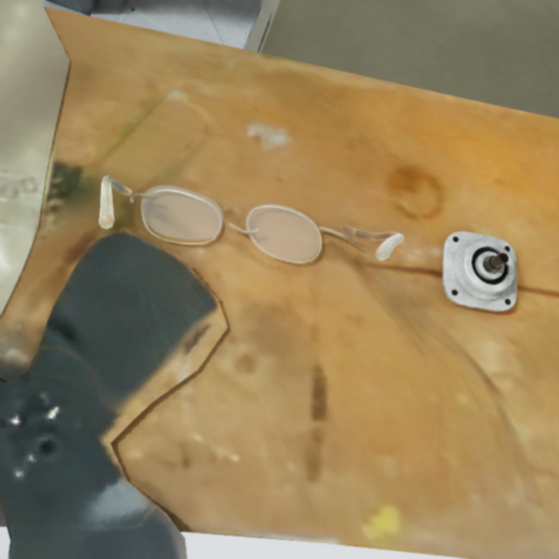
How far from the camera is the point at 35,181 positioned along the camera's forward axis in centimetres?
34.4

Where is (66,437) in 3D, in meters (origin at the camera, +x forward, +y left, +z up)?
(0.301, 0.123, -0.091)

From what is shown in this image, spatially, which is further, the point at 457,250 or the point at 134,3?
the point at 134,3

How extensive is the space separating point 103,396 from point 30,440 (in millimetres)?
45

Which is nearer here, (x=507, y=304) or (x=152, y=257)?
(x=152, y=257)

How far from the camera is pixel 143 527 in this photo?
29.4 centimetres

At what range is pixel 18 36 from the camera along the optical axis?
0.372m

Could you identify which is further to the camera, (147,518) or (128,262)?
(128,262)

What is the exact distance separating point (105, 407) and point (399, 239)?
0.197m

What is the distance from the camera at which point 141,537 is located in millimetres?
292

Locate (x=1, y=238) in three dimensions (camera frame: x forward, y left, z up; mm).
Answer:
(330, 176, 26)

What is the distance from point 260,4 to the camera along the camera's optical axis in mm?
683

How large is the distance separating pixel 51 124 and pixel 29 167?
3.5cm

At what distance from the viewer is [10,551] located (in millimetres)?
283

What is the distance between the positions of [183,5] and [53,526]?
610mm

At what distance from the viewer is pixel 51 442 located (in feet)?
0.981

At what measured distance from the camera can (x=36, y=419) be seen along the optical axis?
302 mm

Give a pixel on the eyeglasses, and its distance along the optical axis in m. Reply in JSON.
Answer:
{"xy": [169, 211], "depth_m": 0.350}
